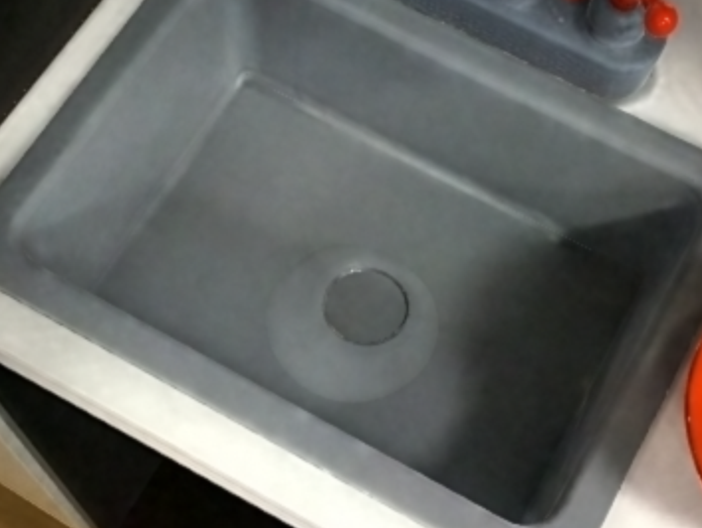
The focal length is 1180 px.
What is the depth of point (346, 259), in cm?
51.5
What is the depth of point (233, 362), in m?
0.495
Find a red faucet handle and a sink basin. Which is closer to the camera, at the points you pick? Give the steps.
Red faucet handle: pixel (625, 0), depth ≈ 43.6 cm
Sink basin: pixel (199, 233), depth ≈ 51.6 cm
Compare the depths: 43.6 < 51.6
Closer: red faucet handle
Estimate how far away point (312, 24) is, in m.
0.493
